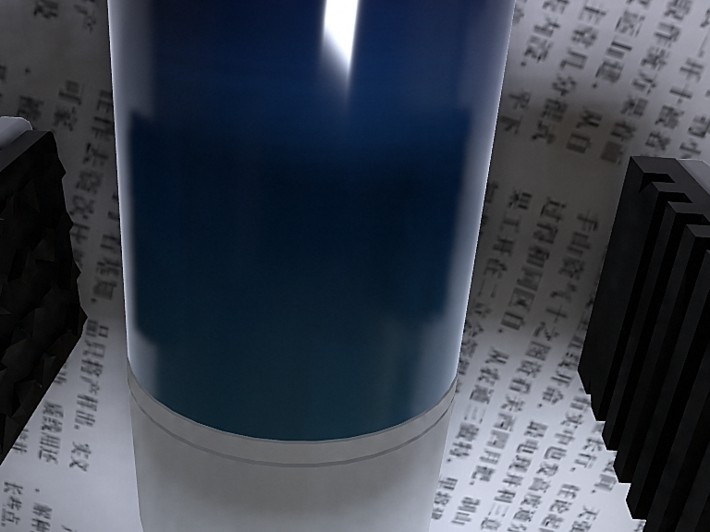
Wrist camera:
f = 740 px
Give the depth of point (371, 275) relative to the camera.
Around 6.0 cm.
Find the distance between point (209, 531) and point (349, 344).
Around 2.5 cm.
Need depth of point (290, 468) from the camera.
Around 6.6 cm.
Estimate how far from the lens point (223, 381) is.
Around 6.4 cm.
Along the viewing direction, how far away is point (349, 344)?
Around 6.2 cm.
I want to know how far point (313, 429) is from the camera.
Around 6.5 cm.
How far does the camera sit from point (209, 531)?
Around 7.2 cm.
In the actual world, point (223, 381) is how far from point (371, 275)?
Around 1.6 cm.
